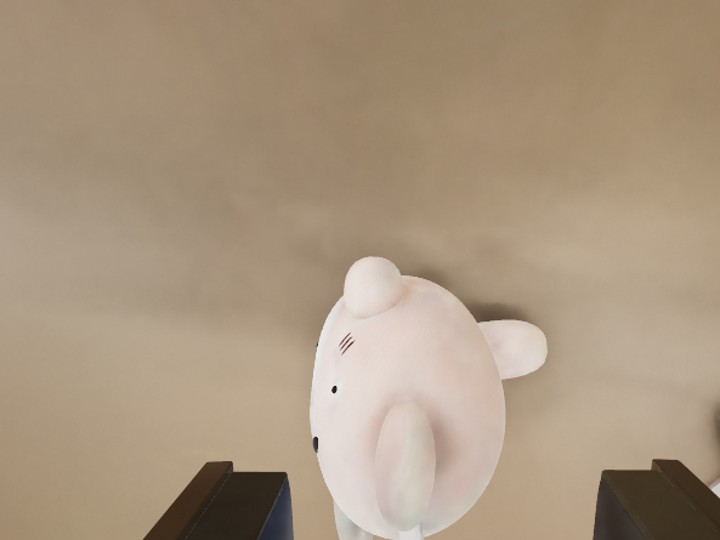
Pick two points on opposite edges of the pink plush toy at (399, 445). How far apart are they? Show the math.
Real size: about 6.0 cm
Endpoints: (309, 411), (489, 480)
Apparent size = sqrt((489 - 309)^2 + (480 - 411)^2) = 193 px
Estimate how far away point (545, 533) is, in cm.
20.5
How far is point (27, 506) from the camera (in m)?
0.201
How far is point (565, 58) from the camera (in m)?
0.161
